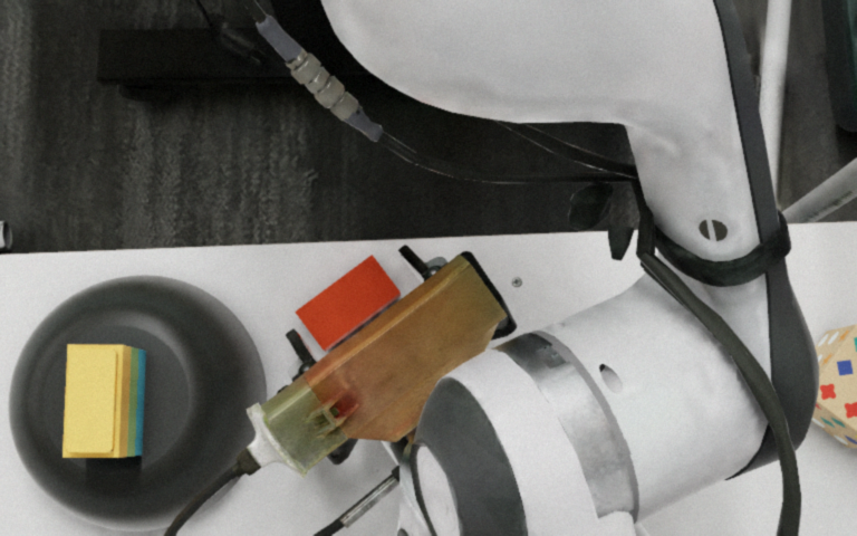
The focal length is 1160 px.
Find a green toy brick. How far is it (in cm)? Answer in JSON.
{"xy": [131, 408], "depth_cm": 68.4}
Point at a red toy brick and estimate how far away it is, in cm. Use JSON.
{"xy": [338, 307], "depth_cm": 77.1}
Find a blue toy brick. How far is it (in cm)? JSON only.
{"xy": [140, 429], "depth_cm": 70.7}
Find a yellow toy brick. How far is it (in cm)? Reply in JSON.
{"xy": [85, 434], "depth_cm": 65.3}
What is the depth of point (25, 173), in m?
1.662
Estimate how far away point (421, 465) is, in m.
0.509
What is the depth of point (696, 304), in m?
0.477
